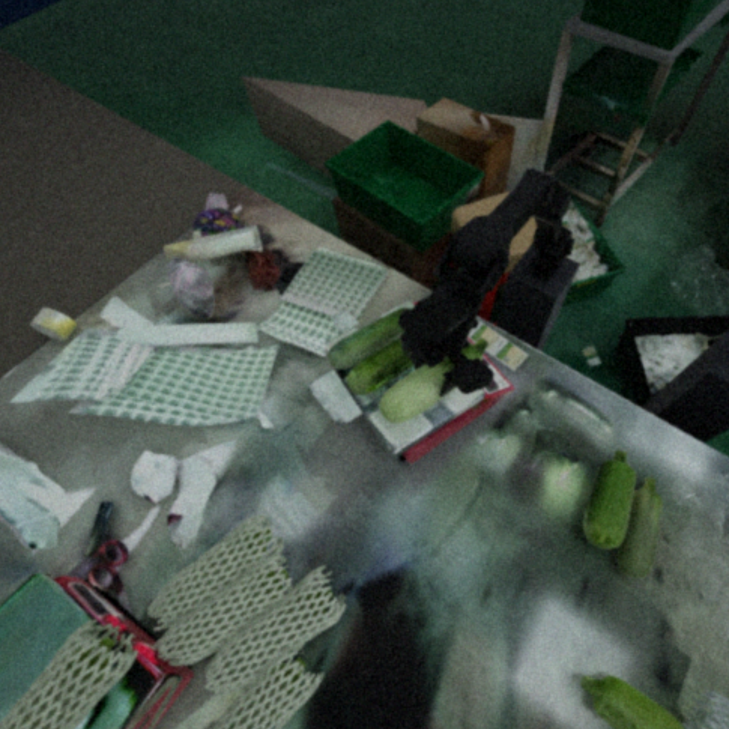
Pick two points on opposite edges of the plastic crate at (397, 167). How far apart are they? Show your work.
Real span: about 41.3 cm
Opposite edges: (374, 221), (426, 141)
Span in the image = sqrt((426 - 374)^2 + (221 - 141)^2) = 95 px
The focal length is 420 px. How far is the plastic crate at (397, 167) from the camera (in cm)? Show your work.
Depth = focal length * real span / span in the image = 420 * 41.3 / 95 = 182.6 cm
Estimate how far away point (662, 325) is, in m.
1.758
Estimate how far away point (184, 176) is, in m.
1.283
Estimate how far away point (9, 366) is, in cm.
99.4
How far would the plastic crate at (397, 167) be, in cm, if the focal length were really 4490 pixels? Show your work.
Depth = focal length * real span / span in the image = 4490 * 41.3 / 95 = 1952.0 cm
